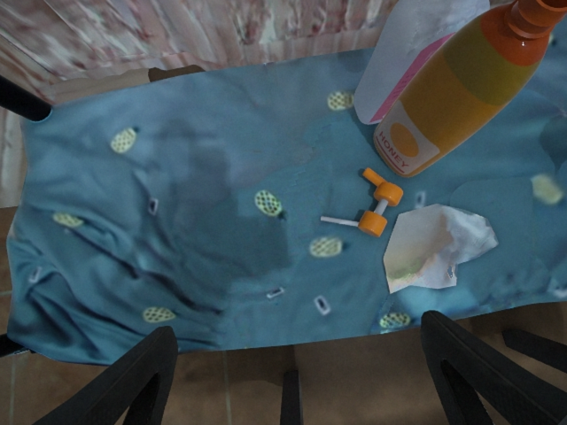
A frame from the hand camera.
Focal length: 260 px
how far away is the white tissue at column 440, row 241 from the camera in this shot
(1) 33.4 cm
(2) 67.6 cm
(1)
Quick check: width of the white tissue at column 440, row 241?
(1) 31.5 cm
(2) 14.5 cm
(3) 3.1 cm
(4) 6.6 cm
(2)
